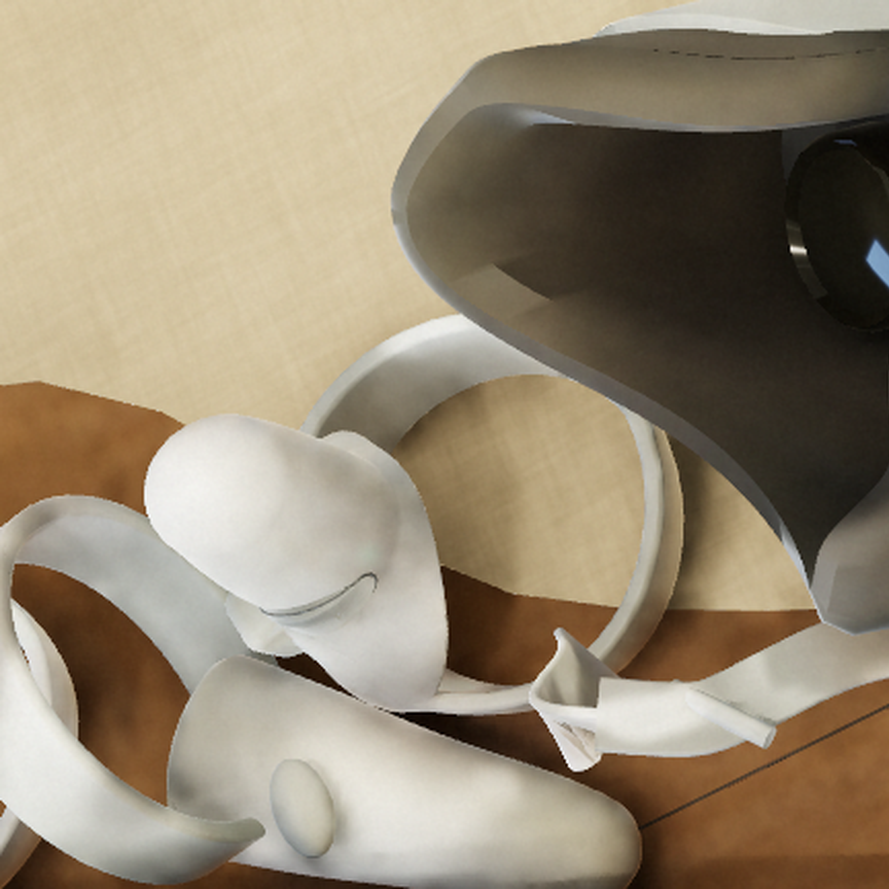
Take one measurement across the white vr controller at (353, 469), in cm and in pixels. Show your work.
Real span ≈ 7.7 cm
Opposite edges: (330, 674), (367, 352)
Span in pixels = √((367 - 330)² + (674 - 352)²) = 324 px
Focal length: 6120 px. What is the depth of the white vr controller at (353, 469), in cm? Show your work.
Depth = focal length × real span / span in pixels = 6120 × 7.7 / 324 = 145.4 cm
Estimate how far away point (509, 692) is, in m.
1.38
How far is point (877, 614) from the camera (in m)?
1.25
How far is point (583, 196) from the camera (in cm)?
136.0
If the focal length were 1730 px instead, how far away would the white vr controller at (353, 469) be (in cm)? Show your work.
Depth = focal length × real span / span in pixels = 1730 × 7.7 / 324 = 41.1 cm
